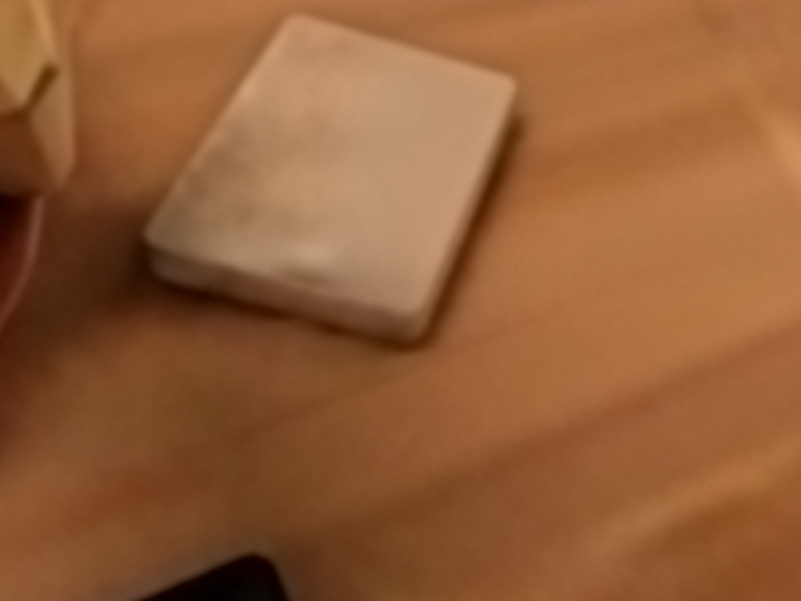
<question>narrower than 50 mm, the white rectangular block @ x=411, y=134?</question>
<answer>Nope.</answer>
<question>From where this photo was taken, how far away is the white rectangular block @ x=411, y=134, in millimetres?</question>
<answer>230</answer>
